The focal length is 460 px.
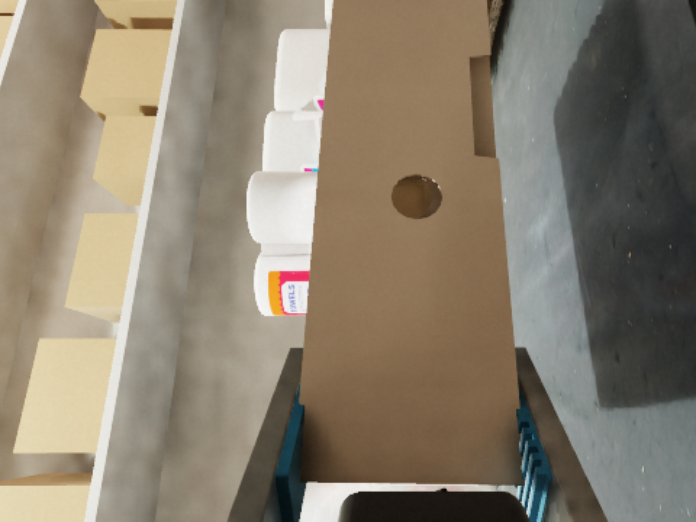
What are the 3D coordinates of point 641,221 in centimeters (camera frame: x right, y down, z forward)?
(19.1, -2.6, 28.5)

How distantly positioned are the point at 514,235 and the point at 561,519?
0.525 m

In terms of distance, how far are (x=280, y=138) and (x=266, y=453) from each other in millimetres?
814

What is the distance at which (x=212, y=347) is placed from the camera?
46.93 inches

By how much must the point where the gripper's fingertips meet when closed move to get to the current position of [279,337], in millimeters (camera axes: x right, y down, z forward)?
(-189, 154, 1037)

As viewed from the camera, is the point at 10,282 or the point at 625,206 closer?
the point at 625,206

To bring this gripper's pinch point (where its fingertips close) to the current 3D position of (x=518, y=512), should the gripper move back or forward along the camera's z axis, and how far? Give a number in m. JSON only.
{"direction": "back", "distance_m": 0.096}

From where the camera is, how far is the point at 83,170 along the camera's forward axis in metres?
1.377

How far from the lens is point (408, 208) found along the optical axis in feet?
1.363

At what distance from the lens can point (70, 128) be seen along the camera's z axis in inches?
56.06

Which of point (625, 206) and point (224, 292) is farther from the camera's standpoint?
point (224, 292)

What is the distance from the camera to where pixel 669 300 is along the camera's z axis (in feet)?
0.840

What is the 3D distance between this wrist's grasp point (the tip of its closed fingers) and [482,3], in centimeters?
14.3

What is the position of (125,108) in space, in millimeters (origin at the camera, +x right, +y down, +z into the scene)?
(-587, -407, 1297)

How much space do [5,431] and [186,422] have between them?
1.381 ft

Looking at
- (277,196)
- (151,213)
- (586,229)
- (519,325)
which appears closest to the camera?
(586,229)

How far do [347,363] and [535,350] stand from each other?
429mm

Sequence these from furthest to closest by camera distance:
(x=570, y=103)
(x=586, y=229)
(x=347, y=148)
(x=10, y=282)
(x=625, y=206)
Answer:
(x=10, y=282) → (x=570, y=103) → (x=586, y=229) → (x=625, y=206) → (x=347, y=148)

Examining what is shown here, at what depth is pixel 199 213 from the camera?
130.9cm

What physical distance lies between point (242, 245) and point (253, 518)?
120.5 cm

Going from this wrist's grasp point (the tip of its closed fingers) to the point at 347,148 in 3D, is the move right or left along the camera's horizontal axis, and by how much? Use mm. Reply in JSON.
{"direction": "left", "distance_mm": 20}

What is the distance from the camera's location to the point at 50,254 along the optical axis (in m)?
1.304

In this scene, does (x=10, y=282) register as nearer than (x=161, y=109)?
No

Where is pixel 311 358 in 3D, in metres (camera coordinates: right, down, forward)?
(-0.010, 0.027, 0.131)

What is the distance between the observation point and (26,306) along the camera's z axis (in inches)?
49.74

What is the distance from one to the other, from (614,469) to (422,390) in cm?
28.7

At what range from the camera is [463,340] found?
0.421ft
